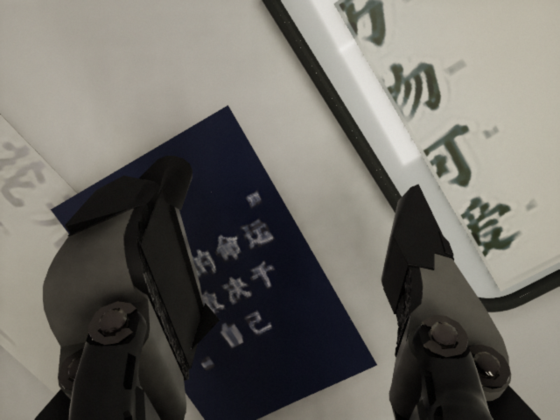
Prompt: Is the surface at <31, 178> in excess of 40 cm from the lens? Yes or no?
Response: No

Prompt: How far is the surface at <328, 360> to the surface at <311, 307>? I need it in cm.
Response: 3.0 cm

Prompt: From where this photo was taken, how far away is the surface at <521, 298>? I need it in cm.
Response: 19.3 cm

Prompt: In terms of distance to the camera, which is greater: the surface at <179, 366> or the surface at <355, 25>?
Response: The surface at <355, 25>

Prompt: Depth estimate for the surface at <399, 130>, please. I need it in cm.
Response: 17.7 cm

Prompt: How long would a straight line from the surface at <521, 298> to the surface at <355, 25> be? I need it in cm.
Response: 13.9 cm

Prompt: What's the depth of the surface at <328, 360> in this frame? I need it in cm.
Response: 21.2 cm

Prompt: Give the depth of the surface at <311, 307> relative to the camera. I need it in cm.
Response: 20.4 cm

